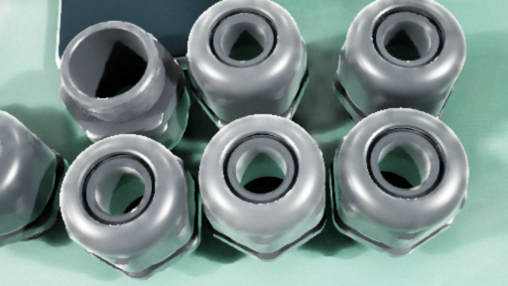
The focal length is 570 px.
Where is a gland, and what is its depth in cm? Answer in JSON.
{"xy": [119, 84], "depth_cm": 21.9}
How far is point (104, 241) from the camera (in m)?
0.166
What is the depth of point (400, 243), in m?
0.175
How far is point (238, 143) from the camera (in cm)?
17.7
